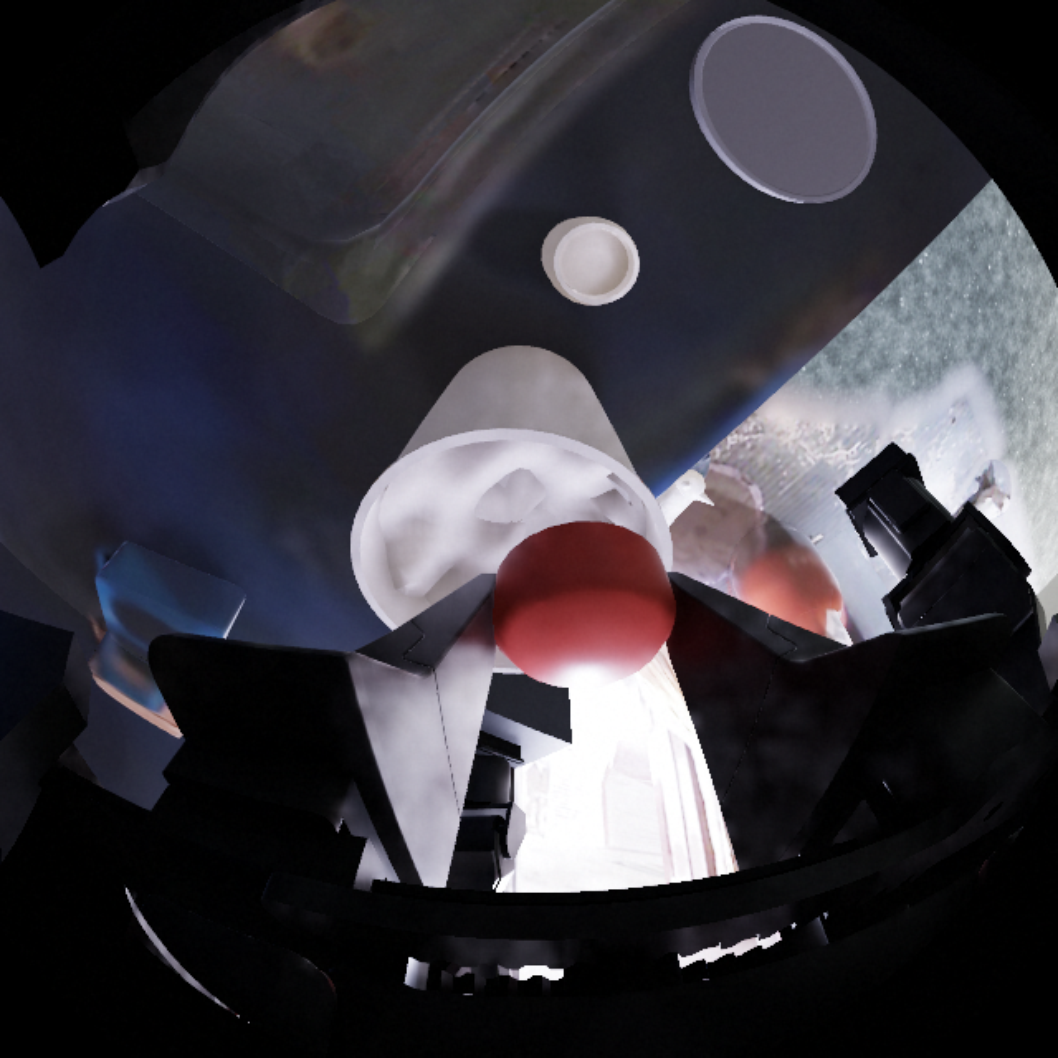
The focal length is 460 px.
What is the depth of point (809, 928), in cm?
3.0
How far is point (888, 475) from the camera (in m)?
0.229
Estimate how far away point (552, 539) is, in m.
0.094
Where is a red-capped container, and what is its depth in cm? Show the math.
Location: (544, 620)
Edge pixels: (494, 604), (676, 604)
Size in the image = 676 - 494 = 182 px
Physical size ≈ 3.9 cm
Depth = focal length * physical size / size in the image = 460 * 3.9 / 182 = 9.9 cm
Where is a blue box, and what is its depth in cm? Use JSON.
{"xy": [209, 604], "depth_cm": 32.4}
